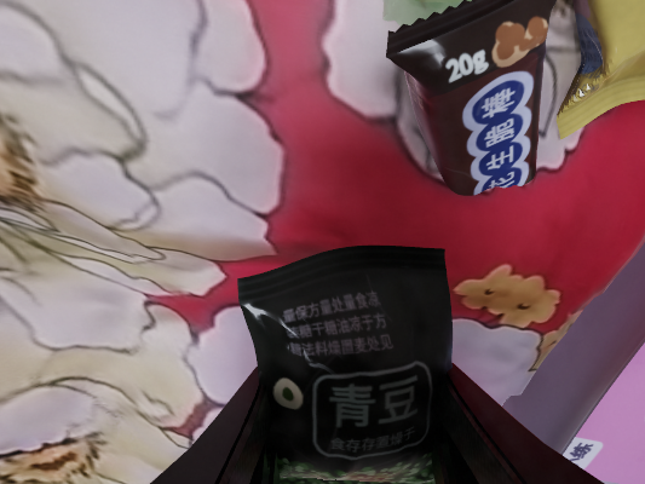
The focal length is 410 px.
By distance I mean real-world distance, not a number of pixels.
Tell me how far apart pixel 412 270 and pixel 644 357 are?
16.3cm

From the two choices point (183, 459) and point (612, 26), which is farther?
point (612, 26)

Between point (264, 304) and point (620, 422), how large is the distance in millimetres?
211

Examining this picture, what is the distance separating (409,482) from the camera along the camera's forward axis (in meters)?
0.10

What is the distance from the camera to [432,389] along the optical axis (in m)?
0.09

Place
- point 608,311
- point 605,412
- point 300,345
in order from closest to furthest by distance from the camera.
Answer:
point 300,345, point 608,311, point 605,412

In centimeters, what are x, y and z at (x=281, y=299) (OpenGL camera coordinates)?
(-0.9, -1.2, -8.7)

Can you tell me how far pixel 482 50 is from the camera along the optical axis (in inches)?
3.47

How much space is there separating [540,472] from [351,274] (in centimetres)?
4.9

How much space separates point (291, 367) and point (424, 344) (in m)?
0.03

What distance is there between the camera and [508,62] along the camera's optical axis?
91mm

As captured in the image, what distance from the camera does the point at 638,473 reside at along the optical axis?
0.22 m

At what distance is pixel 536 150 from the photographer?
0.400 feet

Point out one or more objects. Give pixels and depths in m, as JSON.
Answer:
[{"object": "brown chocolate bar", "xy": [501, 68], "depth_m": 0.092}, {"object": "yellow wrapped bar", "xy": [604, 74], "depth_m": 0.109}]

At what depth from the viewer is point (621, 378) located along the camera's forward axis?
0.19m

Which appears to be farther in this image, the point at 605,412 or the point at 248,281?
the point at 605,412

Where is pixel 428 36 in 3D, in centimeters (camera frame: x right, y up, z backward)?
(2.2, 4.3, -8.6)

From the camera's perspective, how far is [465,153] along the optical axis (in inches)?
4.42
